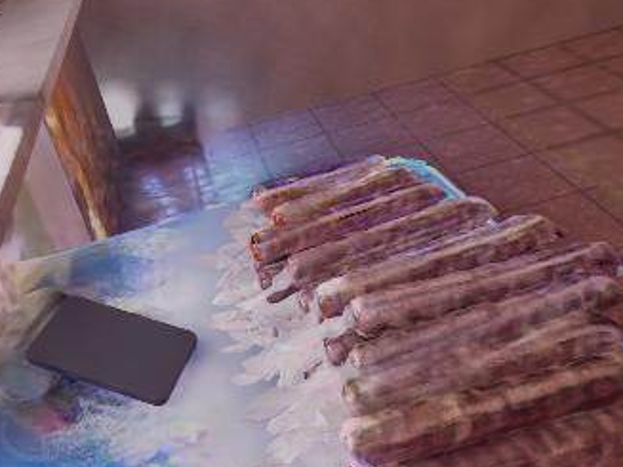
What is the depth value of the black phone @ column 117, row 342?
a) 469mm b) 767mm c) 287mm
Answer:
a
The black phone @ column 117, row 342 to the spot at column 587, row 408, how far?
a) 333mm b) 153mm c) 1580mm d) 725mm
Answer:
a
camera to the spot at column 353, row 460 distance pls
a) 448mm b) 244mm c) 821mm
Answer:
b
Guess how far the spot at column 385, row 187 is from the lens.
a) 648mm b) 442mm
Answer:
b
